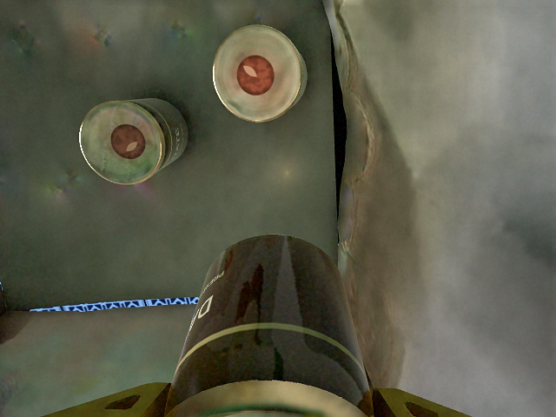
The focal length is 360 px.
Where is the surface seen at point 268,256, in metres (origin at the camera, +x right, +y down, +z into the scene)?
(-0.003, 0.014, 0.103)

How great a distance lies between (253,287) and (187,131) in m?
0.198

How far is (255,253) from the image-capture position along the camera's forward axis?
0.348 ft

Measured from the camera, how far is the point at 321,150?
0.266 m

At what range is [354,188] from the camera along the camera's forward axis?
24.7 centimetres

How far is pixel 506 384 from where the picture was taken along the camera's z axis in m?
0.132

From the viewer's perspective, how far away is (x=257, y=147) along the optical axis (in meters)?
0.272

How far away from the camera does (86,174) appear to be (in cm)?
28.3

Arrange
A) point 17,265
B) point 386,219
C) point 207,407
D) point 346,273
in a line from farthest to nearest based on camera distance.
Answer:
point 17,265
point 346,273
point 386,219
point 207,407

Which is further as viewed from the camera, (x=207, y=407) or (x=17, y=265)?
(x=17, y=265)

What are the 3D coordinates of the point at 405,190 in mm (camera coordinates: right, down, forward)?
(67, -9, 193)

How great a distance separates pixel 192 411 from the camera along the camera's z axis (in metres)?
0.065

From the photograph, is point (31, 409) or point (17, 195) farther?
point (17, 195)

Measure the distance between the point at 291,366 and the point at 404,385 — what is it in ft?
0.472

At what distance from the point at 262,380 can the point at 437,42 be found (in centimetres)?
15.0

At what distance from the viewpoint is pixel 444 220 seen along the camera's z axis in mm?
165

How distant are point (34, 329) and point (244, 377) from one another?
0.964 feet
